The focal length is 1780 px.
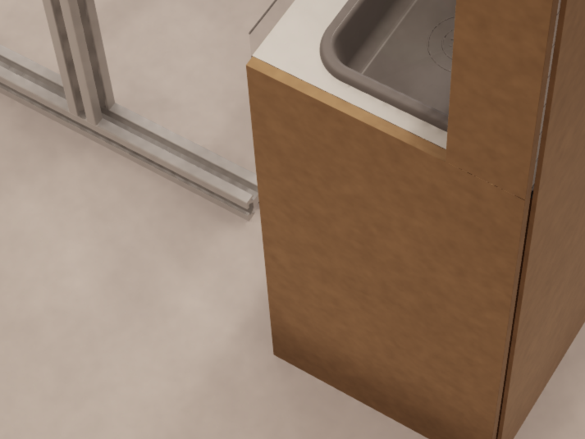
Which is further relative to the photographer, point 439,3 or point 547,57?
point 439,3

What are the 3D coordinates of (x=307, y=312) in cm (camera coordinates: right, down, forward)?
(1.5, 9.5, 183.2)

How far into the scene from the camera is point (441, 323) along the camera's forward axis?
1683 mm

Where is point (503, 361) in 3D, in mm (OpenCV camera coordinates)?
(198, 133, 1675)

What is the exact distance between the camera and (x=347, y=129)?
1.50 m

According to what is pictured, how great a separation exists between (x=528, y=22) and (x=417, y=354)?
0.58m

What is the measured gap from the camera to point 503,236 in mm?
1498

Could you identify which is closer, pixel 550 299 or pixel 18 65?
pixel 550 299

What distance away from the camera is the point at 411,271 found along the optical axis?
1.64 meters

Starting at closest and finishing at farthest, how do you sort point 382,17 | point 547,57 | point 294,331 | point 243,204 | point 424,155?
point 547,57
point 424,155
point 382,17
point 294,331
point 243,204

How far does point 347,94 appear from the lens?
1.50 meters

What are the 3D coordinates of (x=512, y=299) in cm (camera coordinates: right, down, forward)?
(19.4, 7.0, 157.6)

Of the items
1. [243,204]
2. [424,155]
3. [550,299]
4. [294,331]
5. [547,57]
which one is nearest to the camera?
[547,57]

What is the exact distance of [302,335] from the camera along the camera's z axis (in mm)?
1883

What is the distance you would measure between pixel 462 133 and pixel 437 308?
29.5cm

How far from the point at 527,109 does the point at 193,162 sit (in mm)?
792

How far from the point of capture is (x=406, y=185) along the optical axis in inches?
59.92

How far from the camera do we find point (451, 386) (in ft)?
5.83

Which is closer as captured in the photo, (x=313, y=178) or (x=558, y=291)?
(x=313, y=178)

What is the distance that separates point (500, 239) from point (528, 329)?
0.20m

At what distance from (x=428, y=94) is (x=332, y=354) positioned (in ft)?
1.35

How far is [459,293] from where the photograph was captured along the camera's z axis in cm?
161.7

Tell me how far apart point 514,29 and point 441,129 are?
21.7 cm
